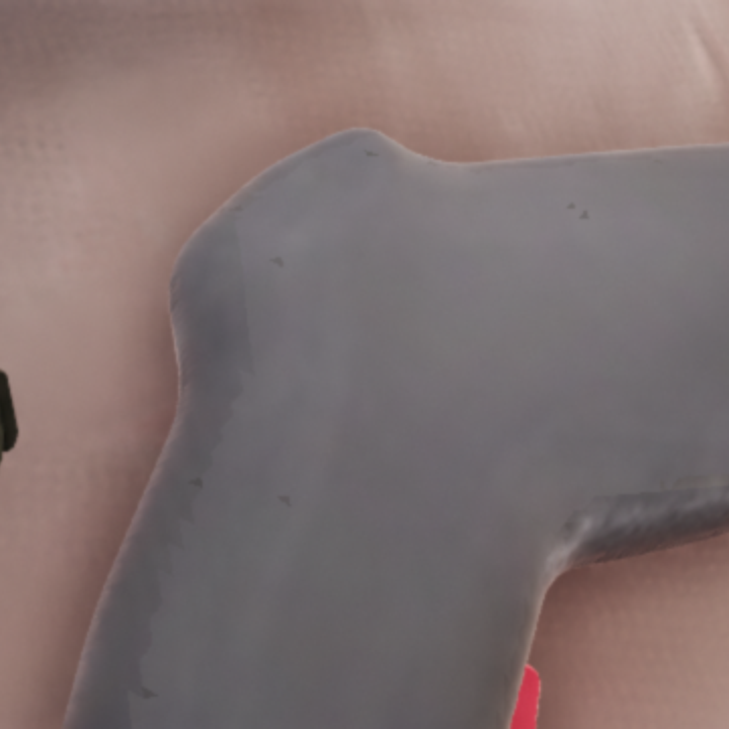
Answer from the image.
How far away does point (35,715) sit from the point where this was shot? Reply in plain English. The distance between the lens and point (35,715) is 16.1 cm.
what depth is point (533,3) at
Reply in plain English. Seen from the camera, point (533,3) lies at a depth of 22.5 cm.
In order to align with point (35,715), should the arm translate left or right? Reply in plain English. For alignment with point (35,715), the direction of travel is left.
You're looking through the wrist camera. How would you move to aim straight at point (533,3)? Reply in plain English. Pointing the fingers straight at point (533,3) calls for a shift of 0.7 cm to the right and 0.8 cm up.
